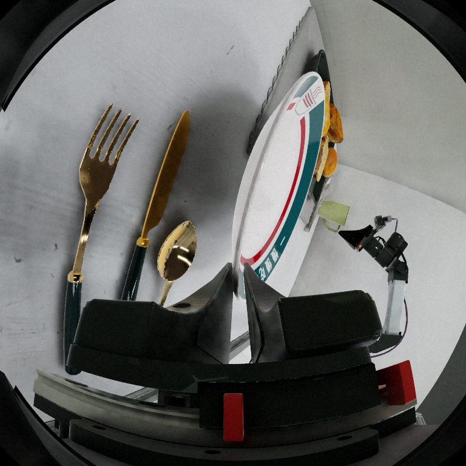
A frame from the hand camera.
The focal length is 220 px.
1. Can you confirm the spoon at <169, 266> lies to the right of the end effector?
nope
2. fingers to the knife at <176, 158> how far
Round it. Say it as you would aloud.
nine centimetres
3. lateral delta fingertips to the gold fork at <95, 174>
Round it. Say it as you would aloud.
left: eight centimetres
